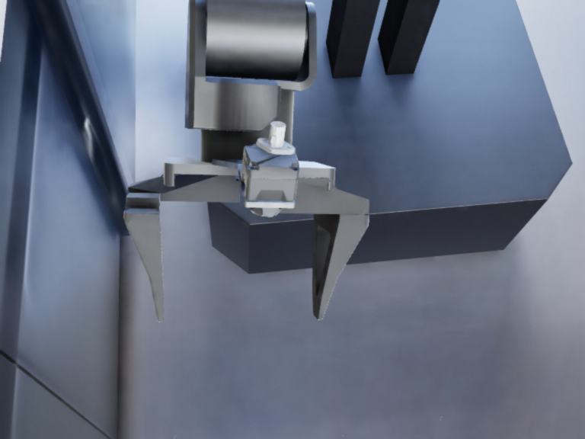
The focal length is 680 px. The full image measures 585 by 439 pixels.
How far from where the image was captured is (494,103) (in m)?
1.165

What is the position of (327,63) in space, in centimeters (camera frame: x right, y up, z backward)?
(6.0, 27.1, -117.9)

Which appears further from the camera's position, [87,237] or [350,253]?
[87,237]

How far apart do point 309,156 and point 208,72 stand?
695mm

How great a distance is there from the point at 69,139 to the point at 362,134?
0.471 metres

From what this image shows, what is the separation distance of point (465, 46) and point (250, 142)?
0.924m

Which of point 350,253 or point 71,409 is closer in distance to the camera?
point 350,253

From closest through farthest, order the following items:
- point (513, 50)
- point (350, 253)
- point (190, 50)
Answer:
point (190, 50), point (350, 253), point (513, 50)

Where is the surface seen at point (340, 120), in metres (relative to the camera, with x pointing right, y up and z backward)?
(0.079, 0.166, -1.129)

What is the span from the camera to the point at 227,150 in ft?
1.311

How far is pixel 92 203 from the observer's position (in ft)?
3.344

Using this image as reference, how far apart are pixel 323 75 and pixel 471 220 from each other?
0.351m

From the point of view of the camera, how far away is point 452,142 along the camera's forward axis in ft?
3.691

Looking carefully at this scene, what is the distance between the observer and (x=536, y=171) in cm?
111.1

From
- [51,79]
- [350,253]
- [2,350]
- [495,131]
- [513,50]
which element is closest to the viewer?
[350,253]

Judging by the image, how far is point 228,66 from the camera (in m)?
0.400

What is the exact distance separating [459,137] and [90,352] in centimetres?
67.3

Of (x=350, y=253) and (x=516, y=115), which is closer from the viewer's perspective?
(x=350, y=253)

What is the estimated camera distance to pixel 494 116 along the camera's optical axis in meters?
1.153

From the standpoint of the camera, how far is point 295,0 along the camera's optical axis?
39.5cm

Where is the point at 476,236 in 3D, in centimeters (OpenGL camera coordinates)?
(32.5, -3.0, -119.8)

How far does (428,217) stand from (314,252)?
667 millimetres

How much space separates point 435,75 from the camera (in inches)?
46.55
